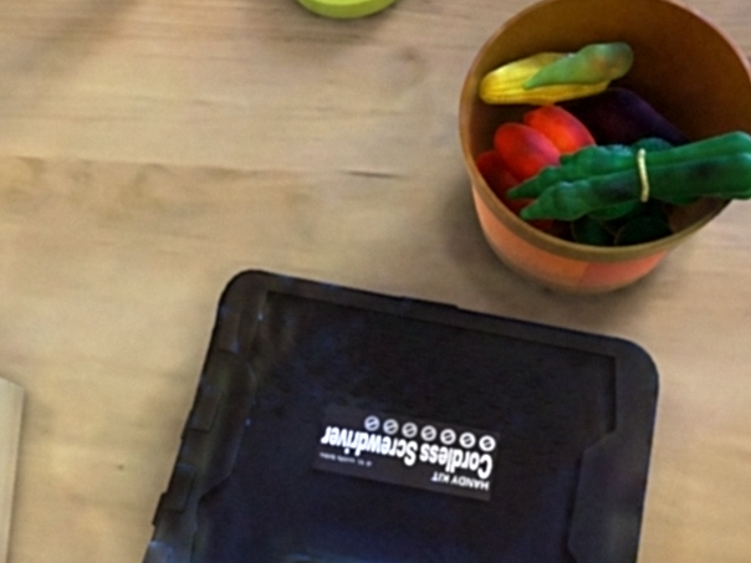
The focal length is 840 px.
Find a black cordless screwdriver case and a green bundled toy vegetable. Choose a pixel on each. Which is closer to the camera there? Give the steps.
Black cordless screwdriver case: at (408, 424), depth ≈ 40.5 cm
Green bundled toy vegetable: at (640, 178), depth ≈ 36.4 cm
Comparison: 36.4 < 40.5
Closer: green bundled toy vegetable
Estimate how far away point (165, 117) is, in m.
0.54
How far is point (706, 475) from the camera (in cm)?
43.7
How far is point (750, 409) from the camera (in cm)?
44.3
